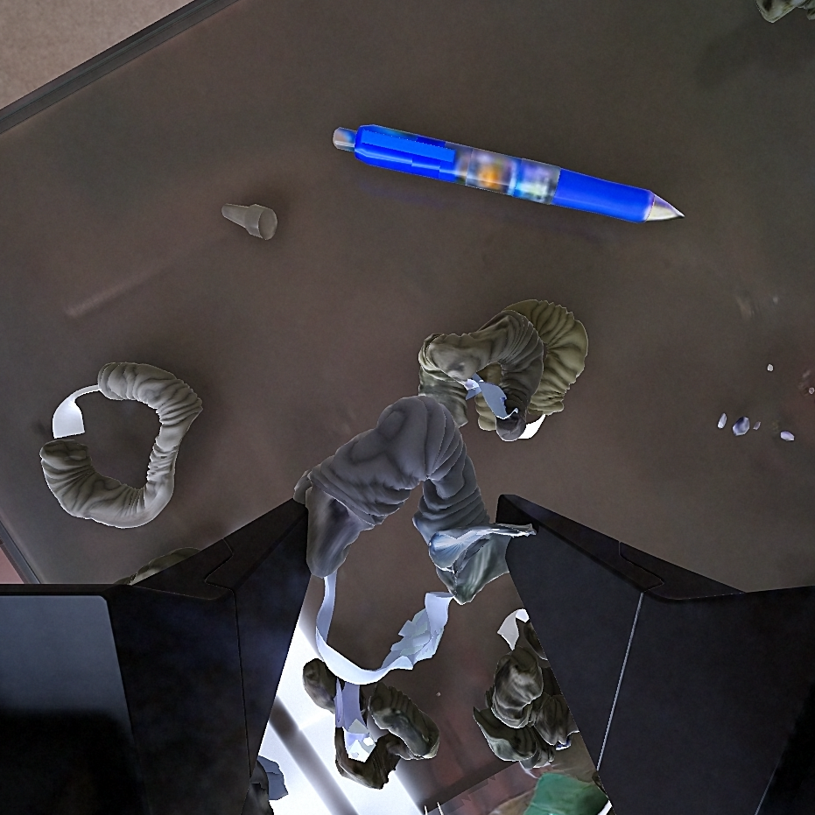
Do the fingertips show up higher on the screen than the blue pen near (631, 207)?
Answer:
no
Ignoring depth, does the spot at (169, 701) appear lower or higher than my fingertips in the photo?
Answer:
lower
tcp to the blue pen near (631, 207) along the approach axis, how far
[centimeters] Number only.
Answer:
8.1
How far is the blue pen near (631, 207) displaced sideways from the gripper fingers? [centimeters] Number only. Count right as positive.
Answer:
10.1
